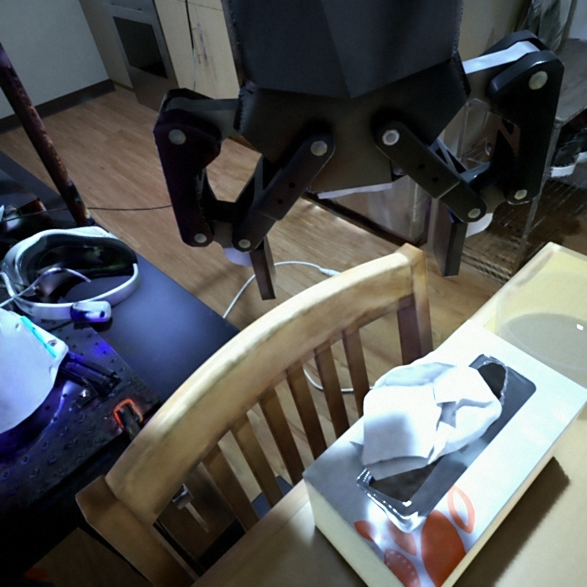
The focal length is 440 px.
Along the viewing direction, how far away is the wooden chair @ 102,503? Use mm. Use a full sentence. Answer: The wooden chair @ 102,503 appears at a camera distance of 381 millimetres.
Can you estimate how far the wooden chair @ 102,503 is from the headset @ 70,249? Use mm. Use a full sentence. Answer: The distance separating the headset @ 70,249 and the wooden chair @ 102,503 is roughly 524 millimetres.
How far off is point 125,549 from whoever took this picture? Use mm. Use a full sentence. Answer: The image puts point 125,549 at a depth of 411 millimetres.
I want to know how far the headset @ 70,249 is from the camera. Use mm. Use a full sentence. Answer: From the lens, the headset @ 70,249 is about 777 millimetres away.
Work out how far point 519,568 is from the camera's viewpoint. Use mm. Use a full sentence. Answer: Point 519,568 lies at roughly 391 millimetres from the camera.
